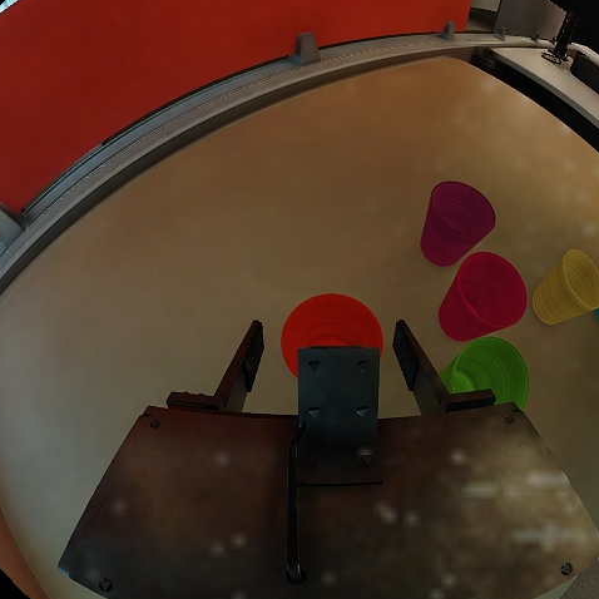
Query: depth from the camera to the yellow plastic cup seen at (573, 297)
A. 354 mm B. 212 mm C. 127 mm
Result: B. 212 mm
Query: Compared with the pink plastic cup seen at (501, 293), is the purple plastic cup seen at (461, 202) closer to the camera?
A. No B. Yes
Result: A. No
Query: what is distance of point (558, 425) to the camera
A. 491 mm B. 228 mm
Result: B. 228 mm
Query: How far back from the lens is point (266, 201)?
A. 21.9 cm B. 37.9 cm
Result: B. 37.9 cm
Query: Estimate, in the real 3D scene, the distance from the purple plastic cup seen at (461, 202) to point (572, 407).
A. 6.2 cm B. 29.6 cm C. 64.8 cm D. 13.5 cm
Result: B. 29.6 cm
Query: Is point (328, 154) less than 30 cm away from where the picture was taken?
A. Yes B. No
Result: B. No
